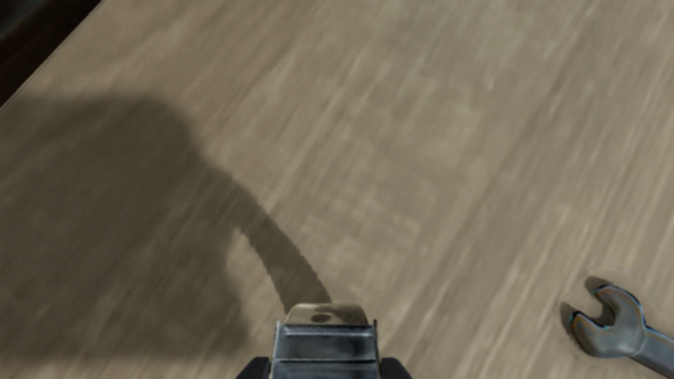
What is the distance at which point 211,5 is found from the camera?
9.47 inches

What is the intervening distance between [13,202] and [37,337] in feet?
0.165

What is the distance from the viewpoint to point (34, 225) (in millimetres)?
205

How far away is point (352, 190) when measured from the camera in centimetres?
21.1

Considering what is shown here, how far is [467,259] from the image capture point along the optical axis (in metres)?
0.202

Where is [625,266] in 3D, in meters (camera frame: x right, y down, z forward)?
(0.100, 0.027, 0.202)

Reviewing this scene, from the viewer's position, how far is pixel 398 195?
21.1 cm

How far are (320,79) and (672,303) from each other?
0.149 metres

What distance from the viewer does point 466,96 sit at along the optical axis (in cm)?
22.6

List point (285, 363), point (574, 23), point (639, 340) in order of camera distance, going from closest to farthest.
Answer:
point (285, 363), point (639, 340), point (574, 23)

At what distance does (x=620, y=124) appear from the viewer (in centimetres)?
22.2

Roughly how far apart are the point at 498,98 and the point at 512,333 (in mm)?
90

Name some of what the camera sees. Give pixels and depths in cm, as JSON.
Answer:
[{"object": "dark open-end wrench", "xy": [606, 342], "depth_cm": 18.8}]

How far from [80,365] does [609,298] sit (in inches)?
6.89

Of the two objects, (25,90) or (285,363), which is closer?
(285,363)

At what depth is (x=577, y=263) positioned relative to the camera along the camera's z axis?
20.2 cm

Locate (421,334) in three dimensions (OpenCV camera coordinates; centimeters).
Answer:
(2.8, 4.8, 19.3)

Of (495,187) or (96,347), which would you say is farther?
(495,187)
